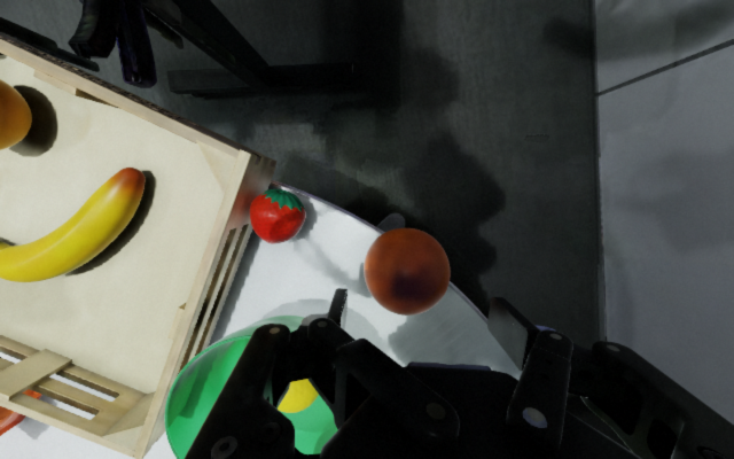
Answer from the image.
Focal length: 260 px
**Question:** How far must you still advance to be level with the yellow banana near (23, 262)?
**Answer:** 4.5 centimeters.

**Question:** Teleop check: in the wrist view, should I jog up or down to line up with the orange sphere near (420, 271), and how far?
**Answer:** Up by 1.3 centimeters.

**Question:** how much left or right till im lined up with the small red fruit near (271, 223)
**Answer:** Left by 10.8 centimeters.

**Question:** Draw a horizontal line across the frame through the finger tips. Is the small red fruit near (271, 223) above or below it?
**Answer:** Above.

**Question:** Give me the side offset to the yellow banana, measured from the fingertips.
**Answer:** Left by 32.1 centimeters.

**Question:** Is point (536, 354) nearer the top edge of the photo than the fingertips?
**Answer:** No.

